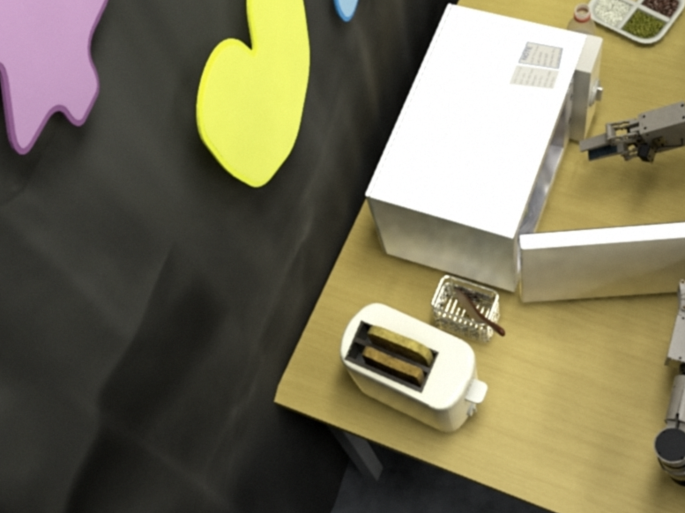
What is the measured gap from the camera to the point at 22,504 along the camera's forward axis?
1096mm

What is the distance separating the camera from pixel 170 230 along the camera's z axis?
130.9cm

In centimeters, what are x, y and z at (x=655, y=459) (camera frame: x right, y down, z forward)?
(52.6, 34.2, 162.3)

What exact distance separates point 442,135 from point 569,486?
63.3 cm

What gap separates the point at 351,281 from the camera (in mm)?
1854

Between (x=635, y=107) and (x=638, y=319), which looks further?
(x=635, y=107)

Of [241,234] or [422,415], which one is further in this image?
[422,415]

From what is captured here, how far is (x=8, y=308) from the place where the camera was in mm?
1050

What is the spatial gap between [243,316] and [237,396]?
13.7 cm

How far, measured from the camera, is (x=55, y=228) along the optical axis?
3.544ft

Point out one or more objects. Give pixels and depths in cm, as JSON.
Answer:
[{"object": "wire utensil holder", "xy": [481, 338], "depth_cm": 173.8}, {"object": "white microwave oven", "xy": [464, 126], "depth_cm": 166.3}]

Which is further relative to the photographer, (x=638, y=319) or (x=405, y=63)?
(x=405, y=63)

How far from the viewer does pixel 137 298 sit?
49.69 inches

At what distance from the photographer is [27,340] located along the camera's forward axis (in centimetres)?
109.1

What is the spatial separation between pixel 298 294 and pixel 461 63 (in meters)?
0.51

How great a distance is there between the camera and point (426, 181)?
1.63m

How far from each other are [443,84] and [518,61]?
138mm

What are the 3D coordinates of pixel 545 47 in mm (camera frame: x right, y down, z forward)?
(358, -369, 1701)
